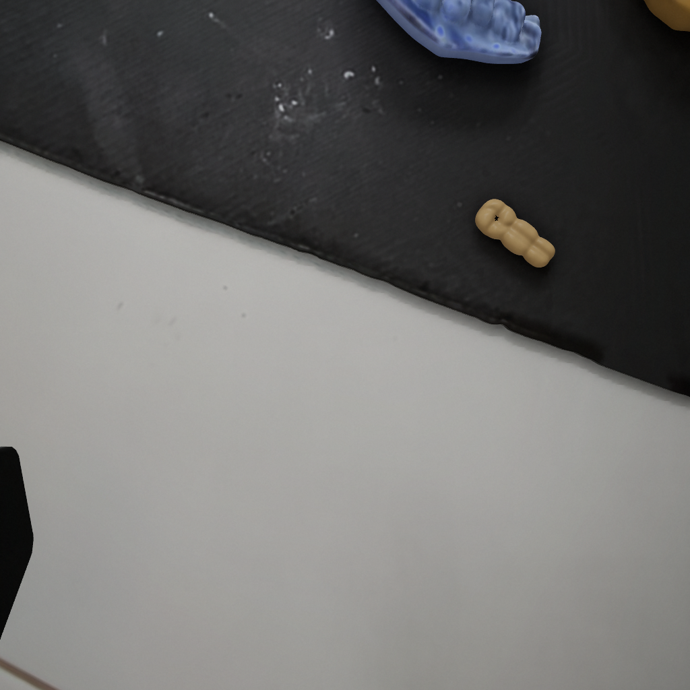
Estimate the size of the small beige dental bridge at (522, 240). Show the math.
Physical size ≈ 2.5 cm
Opposite edges: (480, 208), (549, 260)
Size in the image = √((549 − 480)² + (260 − 208)²) = 86 px
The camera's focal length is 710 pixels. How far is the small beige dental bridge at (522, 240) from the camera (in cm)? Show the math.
Distance from the camera = focal length × physical size ÷ size in the image = 710 × 2.5 ÷ 86 = 20.6 cm
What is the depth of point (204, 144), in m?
0.21
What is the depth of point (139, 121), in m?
0.21
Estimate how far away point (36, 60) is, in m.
0.21
